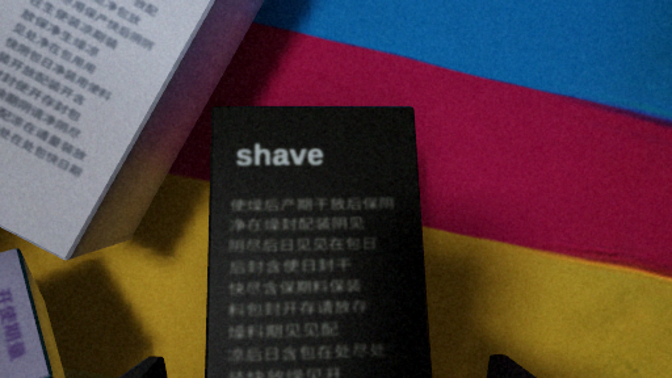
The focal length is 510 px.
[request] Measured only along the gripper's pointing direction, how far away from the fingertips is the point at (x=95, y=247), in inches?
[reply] Looks like 0.5 in.
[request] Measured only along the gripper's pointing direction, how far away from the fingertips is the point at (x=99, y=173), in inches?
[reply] Looks like 0.4 in.
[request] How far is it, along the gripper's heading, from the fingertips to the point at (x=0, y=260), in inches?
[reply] 0.4 in.
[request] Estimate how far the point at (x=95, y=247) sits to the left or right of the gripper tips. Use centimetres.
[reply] Approximately 4.8 cm left.
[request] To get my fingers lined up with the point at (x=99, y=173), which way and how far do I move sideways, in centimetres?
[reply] 4.2 cm left, roughly.
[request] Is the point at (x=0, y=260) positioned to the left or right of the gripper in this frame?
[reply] Left, judging by the image.
